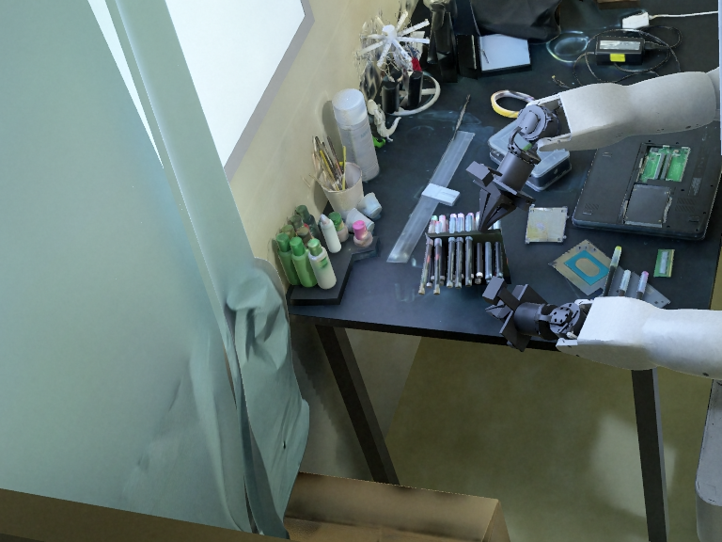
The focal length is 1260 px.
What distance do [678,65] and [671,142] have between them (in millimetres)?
253

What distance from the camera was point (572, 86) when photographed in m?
2.75

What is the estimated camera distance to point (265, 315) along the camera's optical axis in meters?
2.27

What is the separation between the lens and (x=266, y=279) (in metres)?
2.25

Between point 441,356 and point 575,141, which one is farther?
point 441,356

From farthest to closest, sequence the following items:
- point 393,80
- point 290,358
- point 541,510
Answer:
point 541,510 → point 393,80 → point 290,358

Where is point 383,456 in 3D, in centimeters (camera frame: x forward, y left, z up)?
(290.2, -5.1, -42.9)

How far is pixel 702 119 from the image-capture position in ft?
7.48

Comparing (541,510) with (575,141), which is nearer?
(575,141)

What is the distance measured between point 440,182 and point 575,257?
370 mm

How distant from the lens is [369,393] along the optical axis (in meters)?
3.02

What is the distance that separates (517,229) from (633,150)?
0.961 feet

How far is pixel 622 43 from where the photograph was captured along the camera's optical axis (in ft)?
9.04

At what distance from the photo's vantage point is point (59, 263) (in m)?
1.74

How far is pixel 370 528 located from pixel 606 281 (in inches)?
26.55

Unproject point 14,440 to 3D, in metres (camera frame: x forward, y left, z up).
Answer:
(1.692, 0.467, -0.229)

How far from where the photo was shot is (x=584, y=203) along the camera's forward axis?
97.16 inches
